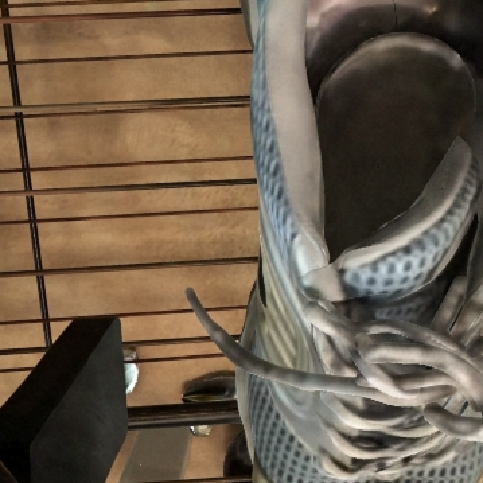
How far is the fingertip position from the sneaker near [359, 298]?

4.6 cm

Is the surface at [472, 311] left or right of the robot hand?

right

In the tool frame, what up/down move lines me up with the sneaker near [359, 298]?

1.1 cm down

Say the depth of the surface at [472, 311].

19.7 cm

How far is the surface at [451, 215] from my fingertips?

5.0 cm

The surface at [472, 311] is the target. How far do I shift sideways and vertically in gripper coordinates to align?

2.3 cm right / 1.6 cm down

